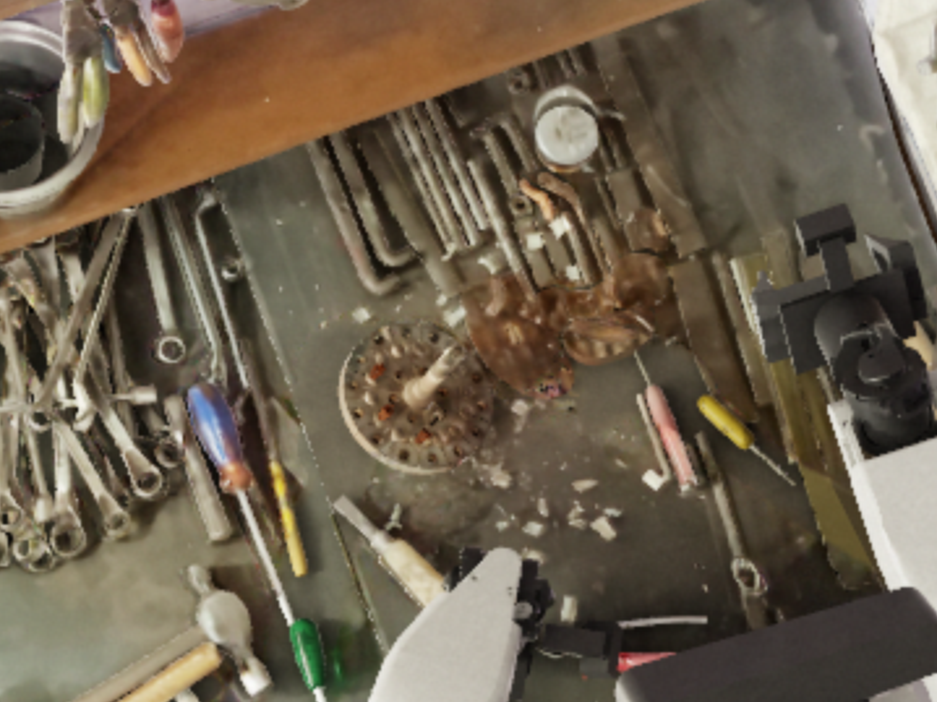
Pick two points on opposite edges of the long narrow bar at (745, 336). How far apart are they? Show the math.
True size: about 14.1 cm
Endpoints: (720, 256), (766, 403)
Size in pixels = sqrt((766 - 720)^2 + (403 - 256)^2) = 154 px
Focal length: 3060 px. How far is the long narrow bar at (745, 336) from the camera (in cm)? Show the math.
Depth = focal length * true size / size in pixels = 3060 * 14.1 / 154 = 280.2 cm
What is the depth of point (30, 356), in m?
2.614
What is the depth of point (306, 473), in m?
2.599
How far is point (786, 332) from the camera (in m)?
2.418
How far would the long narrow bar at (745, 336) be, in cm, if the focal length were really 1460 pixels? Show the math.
Depth = focal length * true size / size in pixels = 1460 * 14.1 / 154 = 133.7 cm
